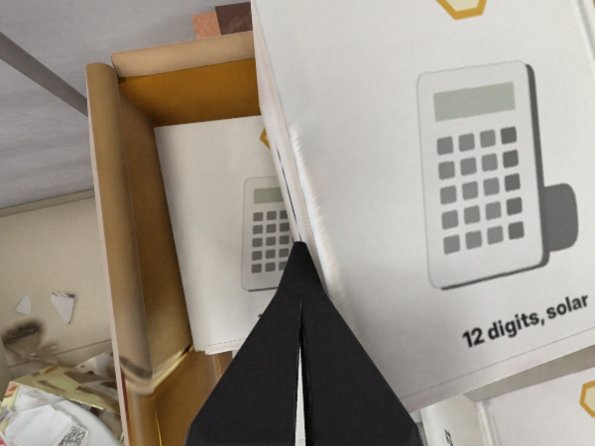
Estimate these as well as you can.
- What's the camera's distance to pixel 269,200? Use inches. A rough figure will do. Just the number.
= 7
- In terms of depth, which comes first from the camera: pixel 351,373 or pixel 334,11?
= pixel 351,373
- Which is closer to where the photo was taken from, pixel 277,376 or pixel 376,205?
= pixel 277,376
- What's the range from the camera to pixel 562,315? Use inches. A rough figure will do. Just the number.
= 4
